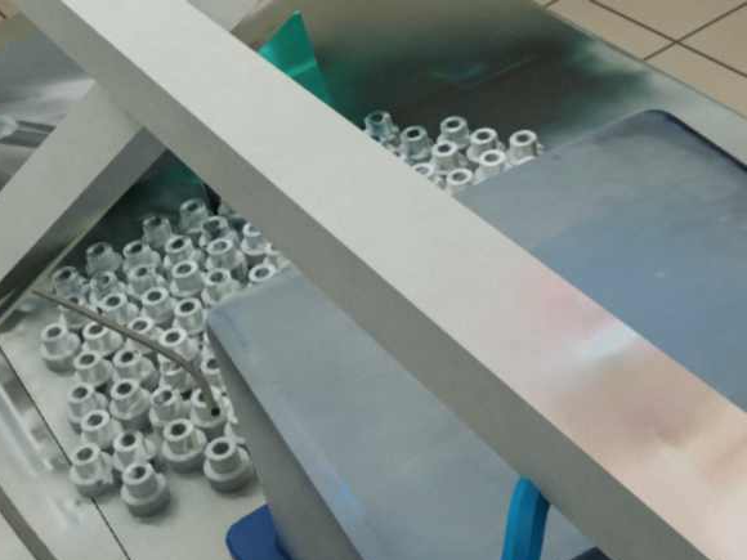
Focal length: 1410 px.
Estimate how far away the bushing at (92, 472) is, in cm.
89.7
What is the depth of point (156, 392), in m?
0.92
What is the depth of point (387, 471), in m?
0.54
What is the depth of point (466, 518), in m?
0.51
